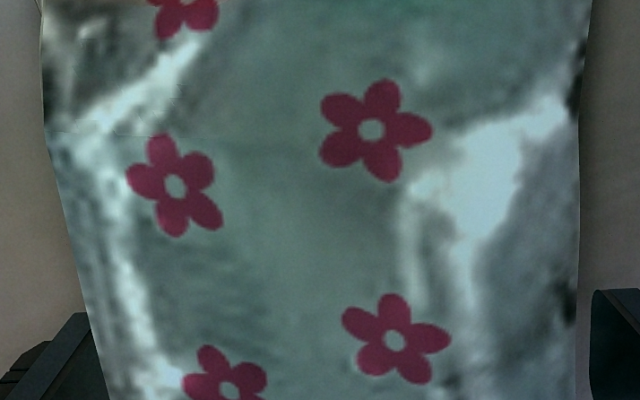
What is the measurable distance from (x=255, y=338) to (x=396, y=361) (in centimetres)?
2.2

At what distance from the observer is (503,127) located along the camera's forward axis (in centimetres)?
12.0

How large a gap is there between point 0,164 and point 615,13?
0.114 metres

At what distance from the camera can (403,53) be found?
0.111 metres

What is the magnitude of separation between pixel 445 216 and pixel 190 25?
46 mm

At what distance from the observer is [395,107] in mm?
111

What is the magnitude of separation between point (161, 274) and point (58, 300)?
56 millimetres

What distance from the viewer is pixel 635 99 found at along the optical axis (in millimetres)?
144

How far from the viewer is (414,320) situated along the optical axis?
0.121 meters

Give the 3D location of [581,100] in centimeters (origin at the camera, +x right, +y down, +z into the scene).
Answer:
(4.7, -1.8, 14.4)

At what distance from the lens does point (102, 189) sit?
0.112 metres

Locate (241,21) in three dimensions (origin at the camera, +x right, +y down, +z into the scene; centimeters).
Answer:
(-1.1, -2.5, 11.1)

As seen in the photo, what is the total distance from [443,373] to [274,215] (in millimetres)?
39

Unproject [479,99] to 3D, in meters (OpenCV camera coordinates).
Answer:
(0.023, -0.015, 0.117)

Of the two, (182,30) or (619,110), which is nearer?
(182,30)

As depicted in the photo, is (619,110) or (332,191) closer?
(332,191)

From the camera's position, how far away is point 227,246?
0.373 feet

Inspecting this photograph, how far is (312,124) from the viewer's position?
11.0 centimetres

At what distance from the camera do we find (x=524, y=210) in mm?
127
